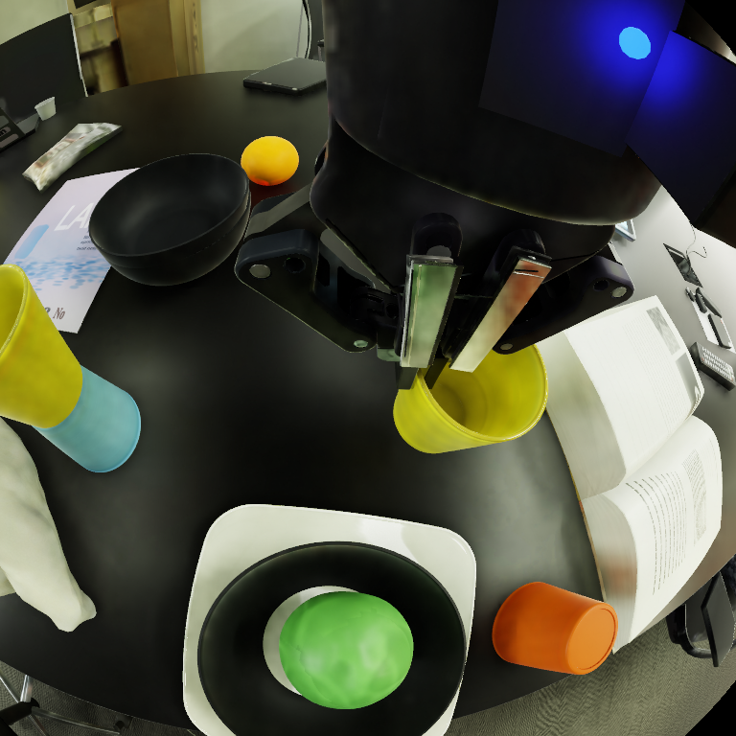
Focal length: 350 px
Of the orange cup at (552, 628) and the black bowl at (208, 194), the one the claw is nearest to is the orange cup.
Aiming the tool tip at the green ball at (361, 655) without moving forward requires 26 mm to the left and 146 mm down.
The axial distance from the jaws to the blue cup at (97, 415) is 33 mm.
The tool-frame vertical offset from the gripper line to the blue cup at (97, 415) comes out to 16 mm down.
